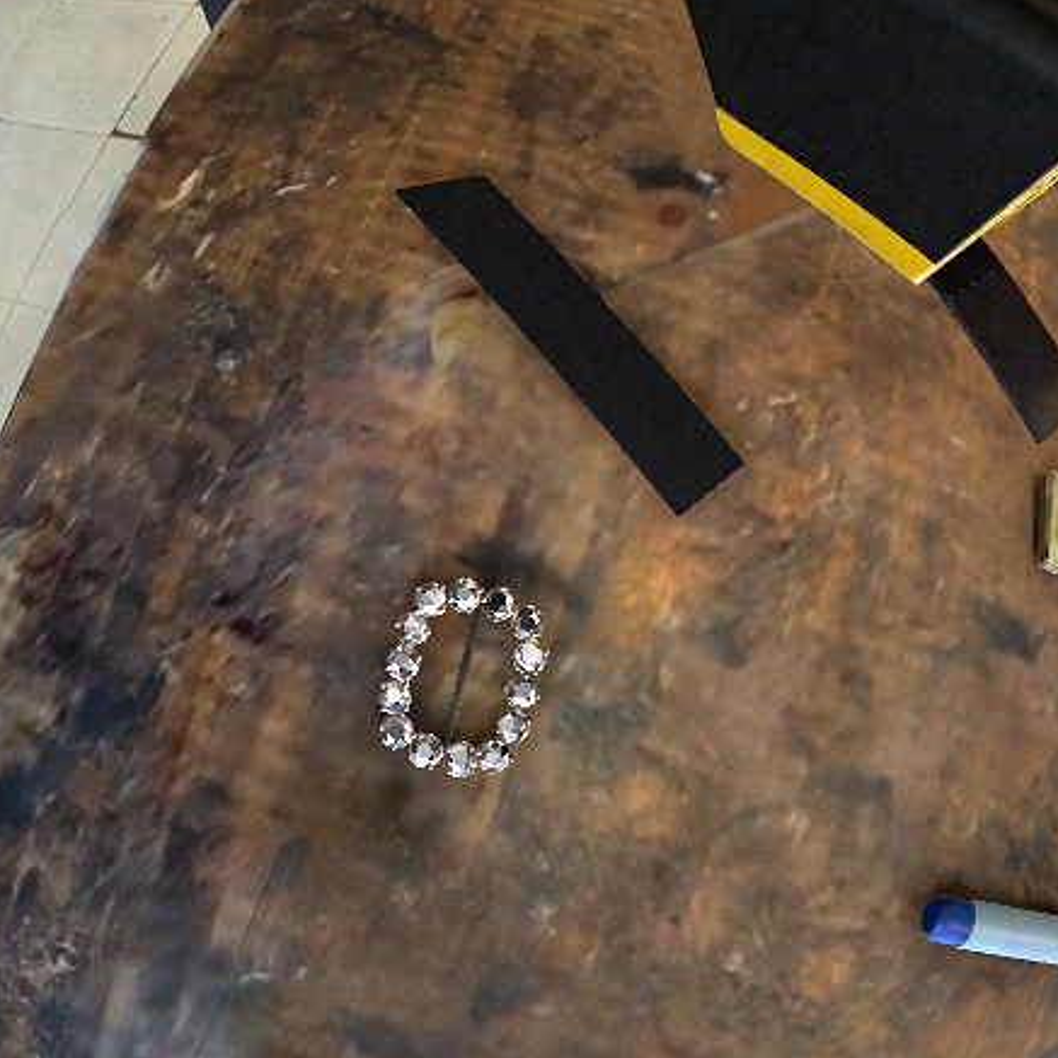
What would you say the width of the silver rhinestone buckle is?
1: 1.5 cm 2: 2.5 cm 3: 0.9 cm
2
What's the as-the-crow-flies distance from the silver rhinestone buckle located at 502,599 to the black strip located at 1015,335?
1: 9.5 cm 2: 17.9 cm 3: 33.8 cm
1
